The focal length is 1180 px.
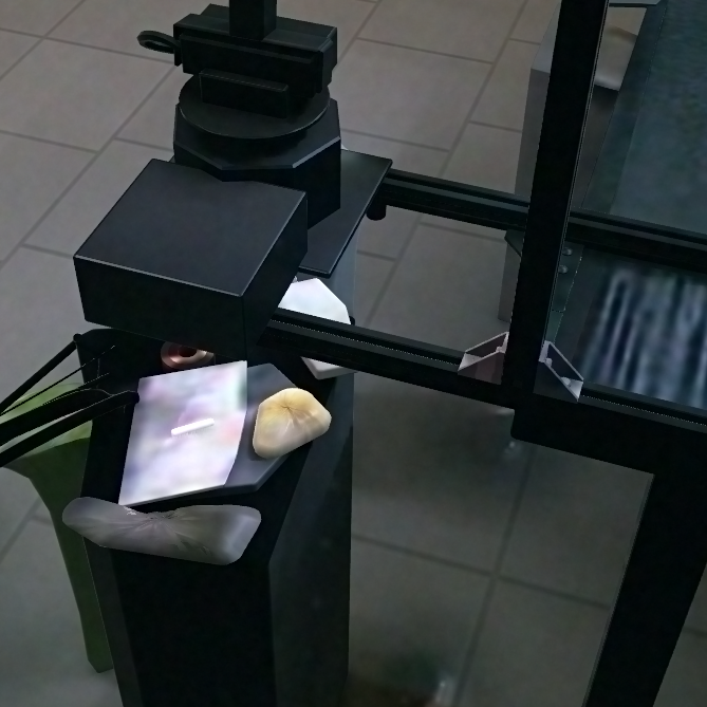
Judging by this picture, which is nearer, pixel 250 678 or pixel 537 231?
pixel 537 231

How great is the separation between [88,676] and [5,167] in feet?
3.627

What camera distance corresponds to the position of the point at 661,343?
30.08 inches

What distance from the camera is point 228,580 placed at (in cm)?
86.1

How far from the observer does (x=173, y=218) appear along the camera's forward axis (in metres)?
0.733

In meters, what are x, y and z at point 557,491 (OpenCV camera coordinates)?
(0.286, 0.194, 1.651)

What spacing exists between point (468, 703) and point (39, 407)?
2.411 ft

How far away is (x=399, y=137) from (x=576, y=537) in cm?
98.0

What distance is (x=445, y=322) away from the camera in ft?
6.236

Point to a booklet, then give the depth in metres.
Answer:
(201, 454), 0.895 metres

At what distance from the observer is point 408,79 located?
2.434 m

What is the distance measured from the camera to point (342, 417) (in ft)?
3.470

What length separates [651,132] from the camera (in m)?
0.940

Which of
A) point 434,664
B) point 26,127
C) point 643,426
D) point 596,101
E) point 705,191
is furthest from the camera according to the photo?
point 26,127

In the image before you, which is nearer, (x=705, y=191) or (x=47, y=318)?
(x=705, y=191)

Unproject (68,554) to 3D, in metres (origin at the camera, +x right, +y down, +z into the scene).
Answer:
(-0.306, 0.215, 1.264)

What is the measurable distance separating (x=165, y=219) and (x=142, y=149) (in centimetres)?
156.3

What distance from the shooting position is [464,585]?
153.5 centimetres

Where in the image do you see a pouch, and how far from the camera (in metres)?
(137, 532), 0.843 metres
